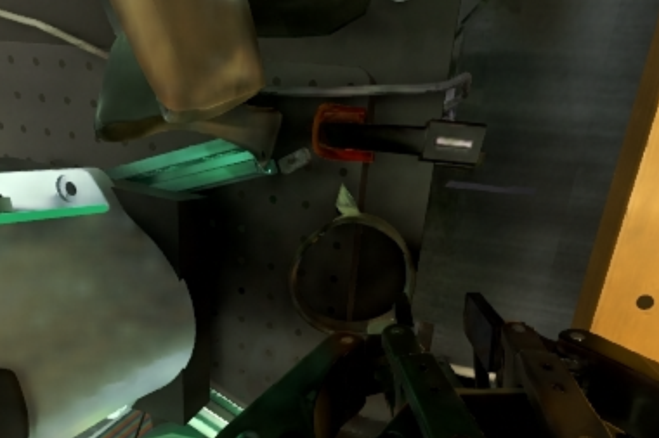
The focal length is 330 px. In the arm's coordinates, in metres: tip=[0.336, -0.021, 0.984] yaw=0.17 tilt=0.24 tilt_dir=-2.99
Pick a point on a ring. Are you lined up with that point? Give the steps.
Ring: at (326, 322)
Spot straight below the gripper: (452, 190)
Error right in the image ~ -0.076 m
Error up in the image ~ -0.035 m
Image right, in the arm's axes = (cos(yaw), sin(yaw)) = (cos(0.17), sin(0.17)) = (0.986, 0.169)
Image up, in the arm's axes = (-sin(yaw), cos(yaw)) = (-0.169, 0.986)
Move = error right * image right + error up * image up = -0.076 * (0.986, 0.169) + (-0.035) * (-0.169, 0.986) = (-0.069, -0.047) m
Target = tip + move = (0.336, -0.021) + (-0.069, -0.047) = (0.267, -0.068) m
Distance to move = sqrt((-0.069)**2 + (-0.047)**2) = 0.083 m
Lined up (within 0.02 m)? 0.083 >= 0.02, so no
